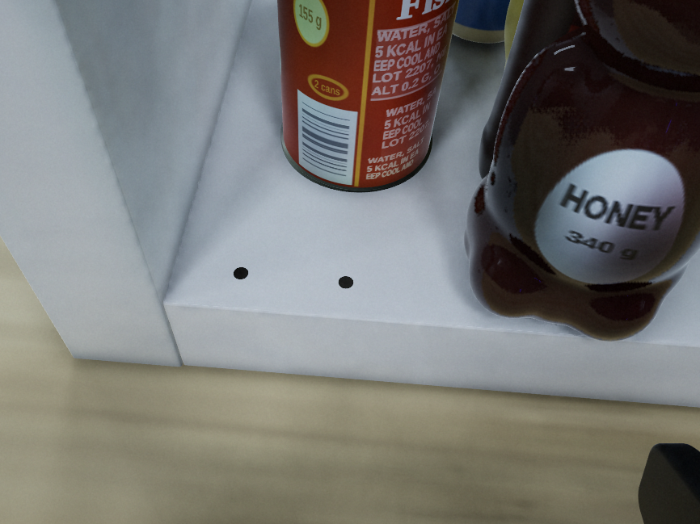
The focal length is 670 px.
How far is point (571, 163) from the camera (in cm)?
14.5
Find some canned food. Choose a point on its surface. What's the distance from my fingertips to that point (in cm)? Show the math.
Where the fingertips would meet: at (309, 473), depth ≈ 8.5 cm
Canned food: at (339, 59), depth ≈ 18.2 cm
Ahead = object depth - fingertip depth = 18.2 - 8.5 = 9.7 cm
Right of the fingertips ≈ 0.4 cm
Down from the fingertips ≈ -8.2 cm
Straight-line distance = √(ahead² + right² + down²) = √(9.7² + 0.4² + (-8.2)²) = 12.7 cm
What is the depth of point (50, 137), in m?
0.144
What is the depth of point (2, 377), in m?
0.221
